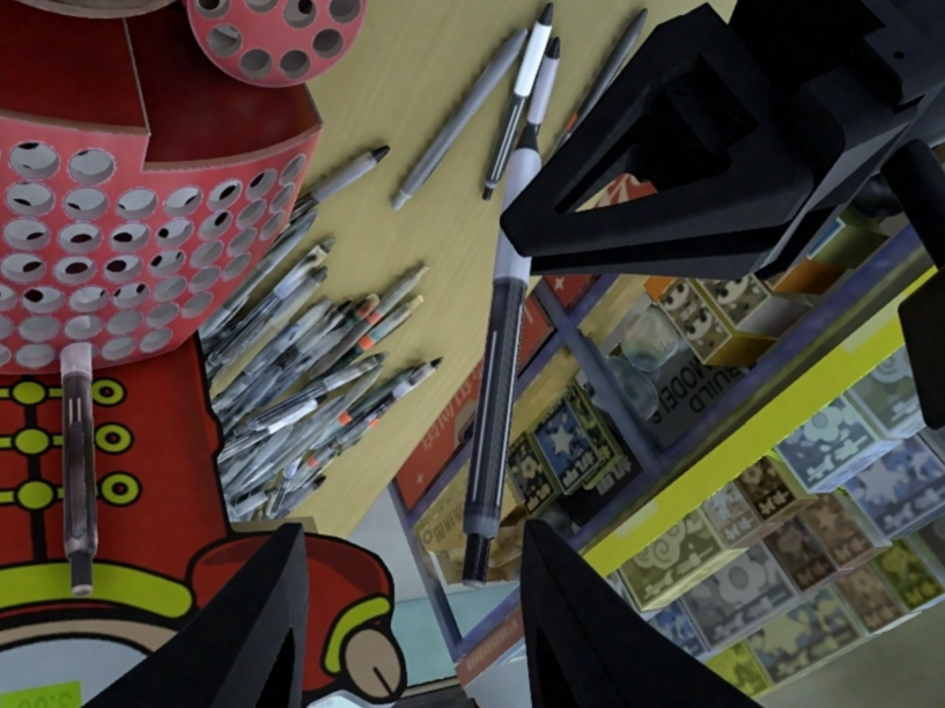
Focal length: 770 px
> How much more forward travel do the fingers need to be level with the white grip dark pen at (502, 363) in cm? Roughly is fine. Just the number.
10
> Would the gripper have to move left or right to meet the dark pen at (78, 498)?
left
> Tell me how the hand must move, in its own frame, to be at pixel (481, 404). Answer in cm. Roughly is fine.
right by 2, down by 3 and forward by 9
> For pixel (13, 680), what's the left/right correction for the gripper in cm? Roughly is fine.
left by 12
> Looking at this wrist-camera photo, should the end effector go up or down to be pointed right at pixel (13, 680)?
down
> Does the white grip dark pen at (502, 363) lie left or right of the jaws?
right
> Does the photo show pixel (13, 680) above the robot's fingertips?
no
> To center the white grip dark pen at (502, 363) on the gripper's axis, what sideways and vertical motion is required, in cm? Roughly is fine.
right by 3 and down by 2
